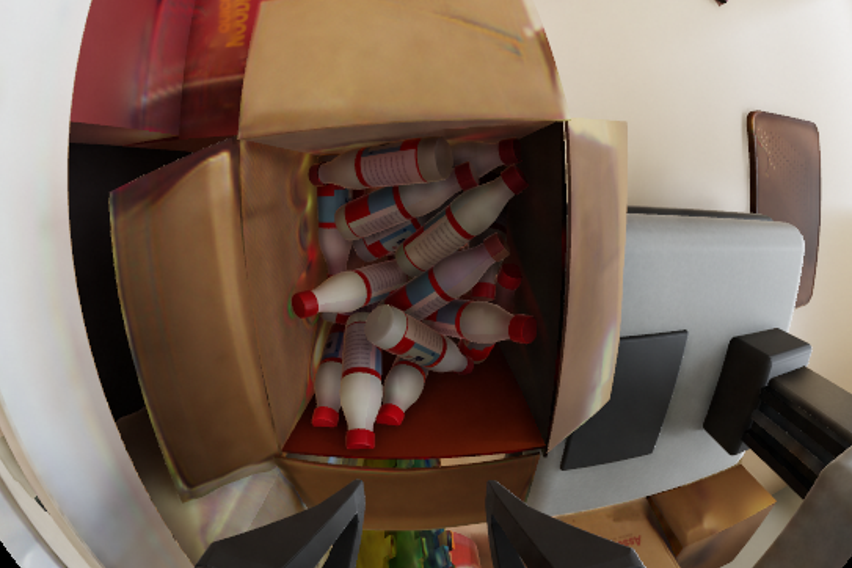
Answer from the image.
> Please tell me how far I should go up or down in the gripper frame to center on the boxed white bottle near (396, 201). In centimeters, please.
up by 13.1 cm
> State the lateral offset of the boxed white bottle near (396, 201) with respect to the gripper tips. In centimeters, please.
left by 3.1 cm
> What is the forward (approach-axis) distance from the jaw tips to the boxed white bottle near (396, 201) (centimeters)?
approximately 22.3 cm
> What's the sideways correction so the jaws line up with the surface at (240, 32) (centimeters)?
left by 20.0 cm
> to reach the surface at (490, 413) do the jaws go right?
yes
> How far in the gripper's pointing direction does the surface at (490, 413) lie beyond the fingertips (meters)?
approximately 0.199 m
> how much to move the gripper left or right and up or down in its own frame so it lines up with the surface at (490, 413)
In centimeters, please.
right by 5.9 cm, down by 7.0 cm
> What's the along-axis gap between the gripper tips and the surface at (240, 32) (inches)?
approximately 7.6 in
